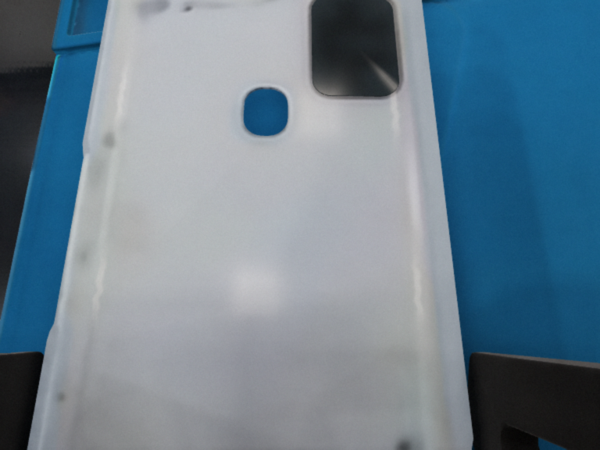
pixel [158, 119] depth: 4 inches
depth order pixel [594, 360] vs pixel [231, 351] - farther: pixel [594, 360]
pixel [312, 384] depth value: 3 inches
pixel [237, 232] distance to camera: 4 inches
